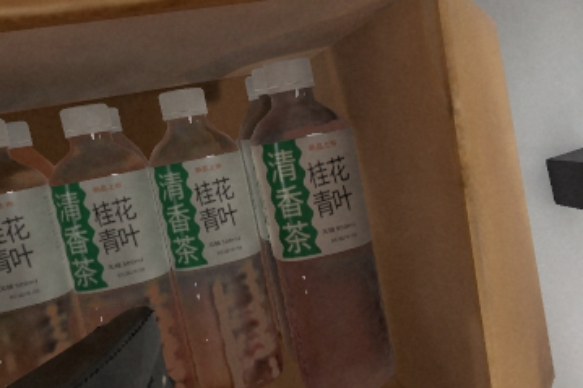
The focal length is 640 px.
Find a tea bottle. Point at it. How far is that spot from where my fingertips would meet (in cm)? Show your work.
Where the fingertips would meet: at (376, 338), depth ≈ 10.2 cm
Tea bottle: at (218, 202), depth ≈ 40.6 cm
Ahead = object depth - fingertip depth = 40.6 - 10.2 = 30.4 cm
Right of the fingertips ≈ -9.6 cm
Down from the fingertips ≈ -2.0 cm
Distance = √(ahead² + right² + down²) = √(30.4² + (-9.6)² + (-2.0)²) = 31.9 cm
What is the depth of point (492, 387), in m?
0.261
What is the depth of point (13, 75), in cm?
29.0
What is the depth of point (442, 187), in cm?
25.8
